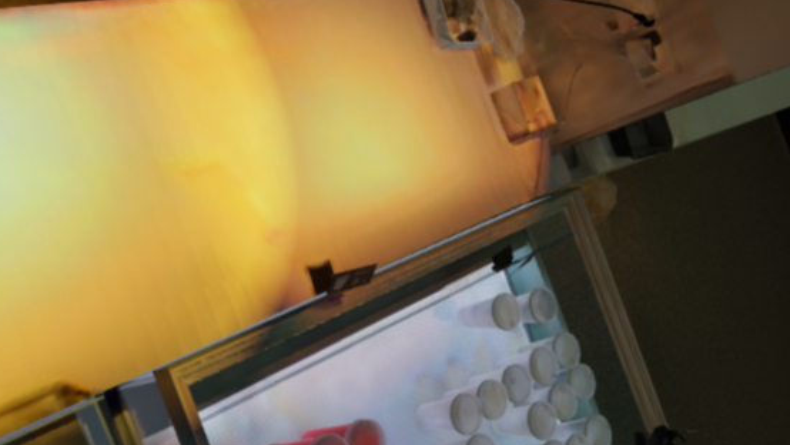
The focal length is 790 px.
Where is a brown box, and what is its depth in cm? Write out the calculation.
Pixel: (529, 91)
Edge pixels: (512, 81), (533, 133)
Size in pixels = √((533 − 512)² + (133 − 81)²) = 56 px
True size ≈ 12.8 cm
Distance = focal length × true size ÷ size in pixels = 790 × 12.8 ÷ 56 = 180.6 cm
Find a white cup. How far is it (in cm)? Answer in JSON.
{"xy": [494, 395], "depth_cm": 180.4}
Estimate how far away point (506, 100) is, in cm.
177.8
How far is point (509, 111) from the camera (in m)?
1.782
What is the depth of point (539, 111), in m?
1.788
